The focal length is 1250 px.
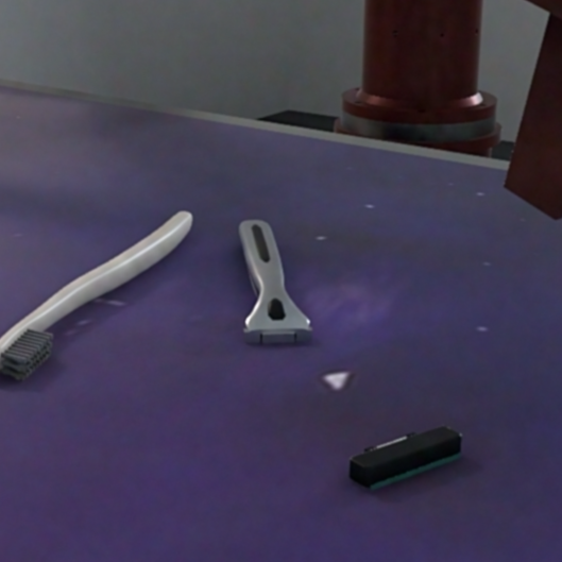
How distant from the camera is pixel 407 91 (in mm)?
1041

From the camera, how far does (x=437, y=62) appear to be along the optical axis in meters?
1.032

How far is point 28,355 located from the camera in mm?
440

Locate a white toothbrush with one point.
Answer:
(16, 354)

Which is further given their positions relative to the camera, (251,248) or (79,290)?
(251,248)

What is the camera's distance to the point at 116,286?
1.732ft

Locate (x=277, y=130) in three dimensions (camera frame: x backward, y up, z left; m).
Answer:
(-0.832, 0.100, 0.002)

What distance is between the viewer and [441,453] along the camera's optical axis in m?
0.382

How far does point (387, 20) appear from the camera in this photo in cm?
103.2

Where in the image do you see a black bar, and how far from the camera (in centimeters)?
(386, 463), 36.9 centimeters

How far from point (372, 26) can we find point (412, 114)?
0.084 metres

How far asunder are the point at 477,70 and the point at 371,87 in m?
0.091

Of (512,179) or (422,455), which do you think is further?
(512,179)

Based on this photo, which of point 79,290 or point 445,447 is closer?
point 445,447

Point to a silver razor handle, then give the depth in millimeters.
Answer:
(260,251), 537 millimeters

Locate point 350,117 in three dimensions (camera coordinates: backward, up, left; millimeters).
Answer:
(-1068, 139, -59)

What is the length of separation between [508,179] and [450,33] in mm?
645

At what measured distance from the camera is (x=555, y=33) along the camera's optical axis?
0.378 m

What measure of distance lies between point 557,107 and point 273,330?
145mm

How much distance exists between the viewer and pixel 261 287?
49.8 centimetres
